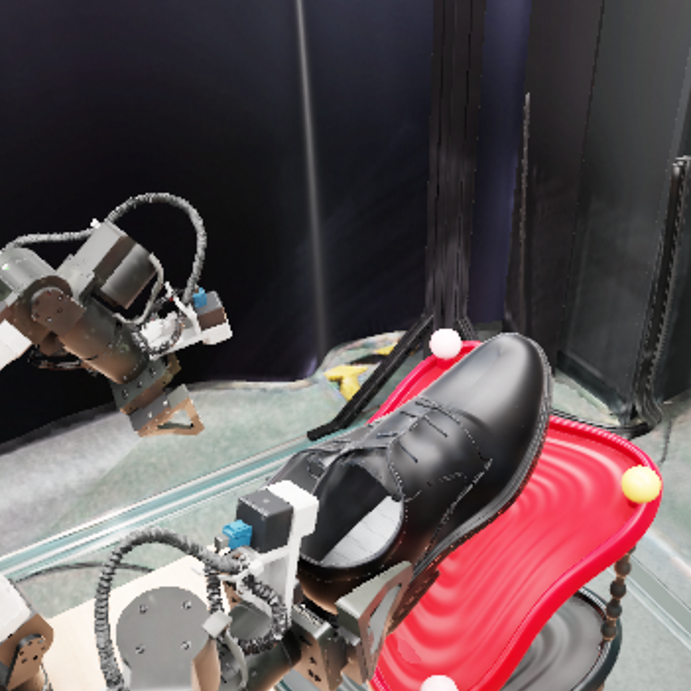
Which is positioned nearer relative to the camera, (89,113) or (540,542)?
(540,542)

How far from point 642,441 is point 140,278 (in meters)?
1.796

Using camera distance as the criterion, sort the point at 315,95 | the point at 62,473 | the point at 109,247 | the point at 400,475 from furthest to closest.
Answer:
the point at 62,473 → the point at 315,95 → the point at 109,247 → the point at 400,475

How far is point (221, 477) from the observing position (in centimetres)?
237.1

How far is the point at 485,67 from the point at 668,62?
49.8cm

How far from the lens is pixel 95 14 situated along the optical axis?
1.977 m

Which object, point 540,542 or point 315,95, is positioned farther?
point 315,95

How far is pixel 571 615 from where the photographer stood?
102.5 cm

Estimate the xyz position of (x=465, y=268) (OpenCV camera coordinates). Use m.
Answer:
(0.280, -0.181, 2.352)

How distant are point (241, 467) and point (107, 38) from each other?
3.370ft

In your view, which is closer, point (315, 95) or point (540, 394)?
point (540, 394)

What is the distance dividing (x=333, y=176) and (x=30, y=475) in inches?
41.13

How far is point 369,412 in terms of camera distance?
8.327 feet

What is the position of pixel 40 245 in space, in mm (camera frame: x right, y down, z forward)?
(-691, -227, 2225)

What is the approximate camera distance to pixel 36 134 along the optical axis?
207.0 cm

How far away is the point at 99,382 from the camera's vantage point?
8.268ft

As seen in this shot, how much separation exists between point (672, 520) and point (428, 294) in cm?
75.4

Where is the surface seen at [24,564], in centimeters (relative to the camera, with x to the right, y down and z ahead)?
(-70.5, 47.9, 217.5)

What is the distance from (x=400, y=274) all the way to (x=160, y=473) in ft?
2.668

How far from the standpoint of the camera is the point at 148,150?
85.94 inches

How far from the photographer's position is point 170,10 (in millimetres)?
2004

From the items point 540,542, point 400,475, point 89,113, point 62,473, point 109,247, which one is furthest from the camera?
point 62,473

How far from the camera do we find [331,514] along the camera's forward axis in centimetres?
76.4
